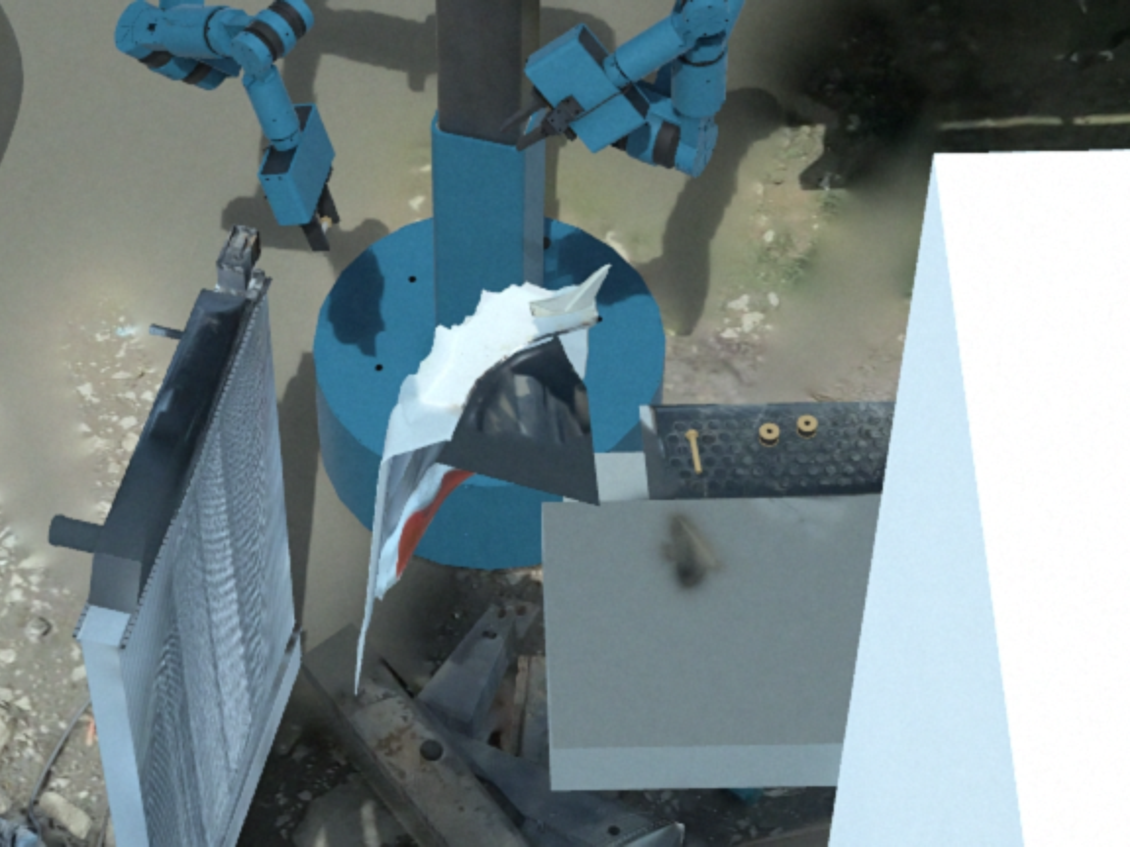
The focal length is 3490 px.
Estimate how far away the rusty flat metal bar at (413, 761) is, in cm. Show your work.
Real size ≈ 11.7 cm
Opposite edges: (390, 782), (448, 731)
Size in the image = √((448 - 390)² + (782 - 731)²) = 77 px
Depth = focal length × real size / size in the image = 3490 × 11.7 / 77 = 530.3 cm
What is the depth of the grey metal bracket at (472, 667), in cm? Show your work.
Real size ≈ 9.1 cm
Opposite edges: (449, 655), (499, 681)
Size in the image = √((499 - 449)² + (681 - 655)²) = 56 px
Depth = focal length × real size / size in the image = 3490 × 9.1 / 56 = 567.1 cm
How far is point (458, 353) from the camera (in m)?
4.374
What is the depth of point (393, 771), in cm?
524.3
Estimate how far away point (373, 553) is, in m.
4.369
